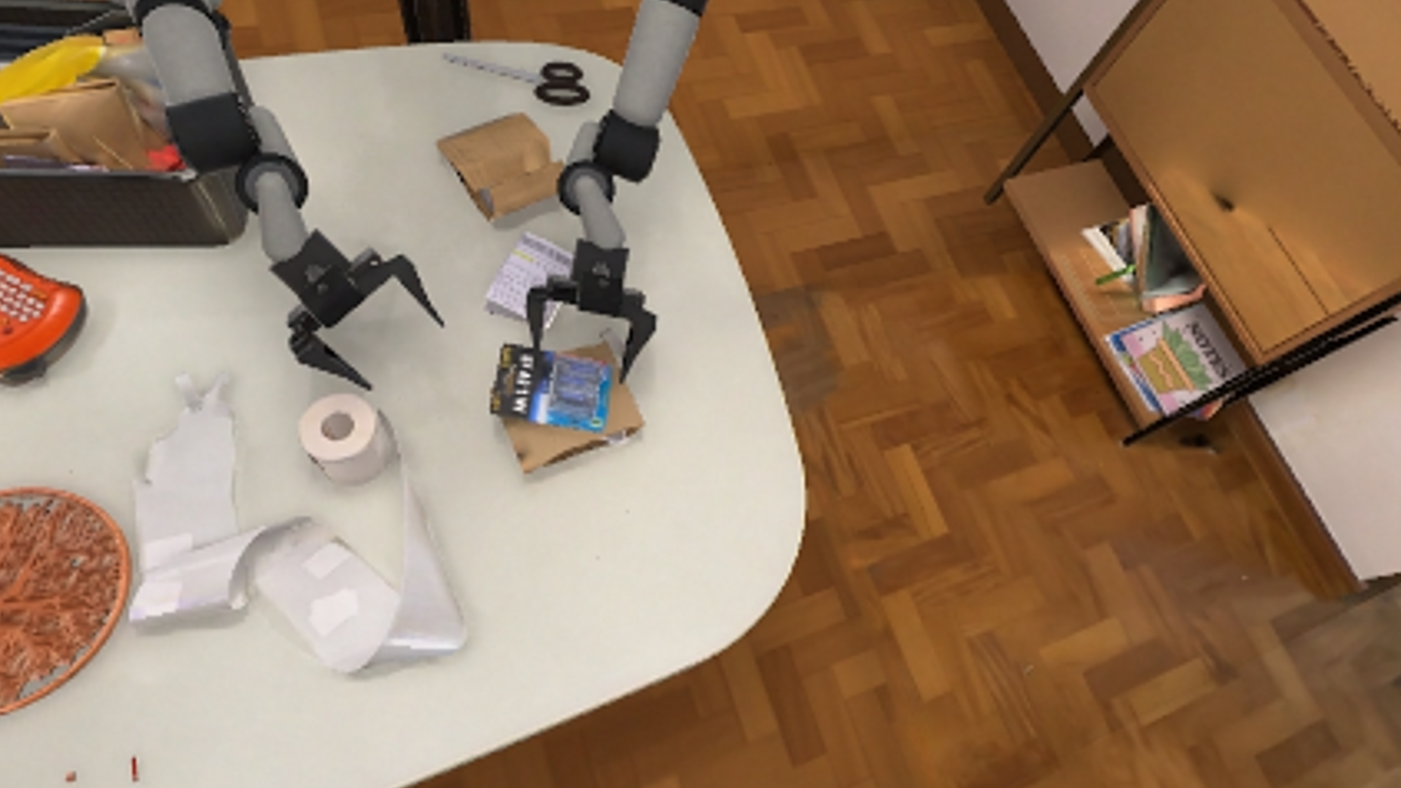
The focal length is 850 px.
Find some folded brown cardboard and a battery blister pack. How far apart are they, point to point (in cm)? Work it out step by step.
Folded brown cardboard: pixel (488, 147), depth ≈ 107.2 cm
Battery blister pack: pixel (541, 398), depth ≈ 92.5 cm
Difference in the image plane ≈ 32.4 cm
Depth difference = 107.2 − 92.5 = 14.7 cm
Straight-line distance = √(difference in the image plane² + depth difference²) = √(32.4² + 14.7²) = 35.6 cm
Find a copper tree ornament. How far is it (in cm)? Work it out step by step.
Location: (14, 577)
Opposite edges: (21, 487), (21, 707)
Size in the image = 707 − 487 = 220 px
True size ≈ 20.7 cm
Depth = focal length × true size ÷ size in the image = 850 × 20.7 ÷ 220 = 80.0 cm
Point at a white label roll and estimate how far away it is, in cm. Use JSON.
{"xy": [349, 425], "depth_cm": 88.1}
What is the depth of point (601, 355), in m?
0.981
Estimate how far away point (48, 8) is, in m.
0.903
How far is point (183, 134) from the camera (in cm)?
71.6
